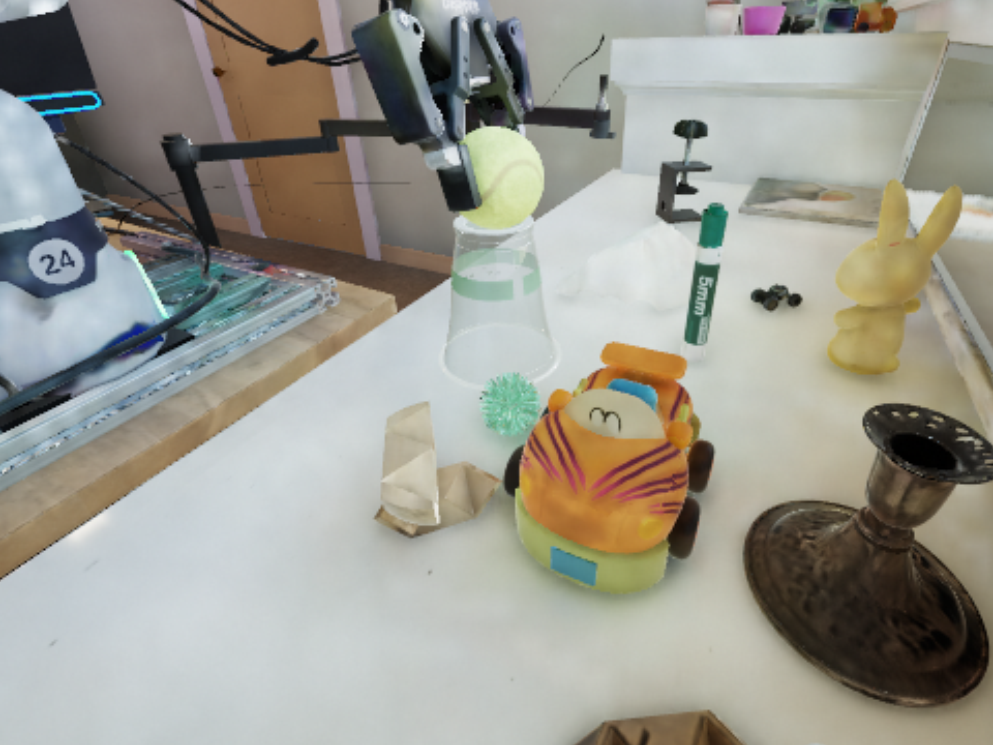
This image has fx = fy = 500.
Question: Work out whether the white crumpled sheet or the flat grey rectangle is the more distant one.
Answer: The flat grey rectangle, I'd say.

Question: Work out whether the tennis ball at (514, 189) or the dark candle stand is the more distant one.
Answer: The tennis ball, I'd say.

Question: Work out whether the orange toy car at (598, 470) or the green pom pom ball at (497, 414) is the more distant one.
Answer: The green pom pom ball, I'd say.

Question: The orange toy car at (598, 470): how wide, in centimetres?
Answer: Maybe 9.9 cm.

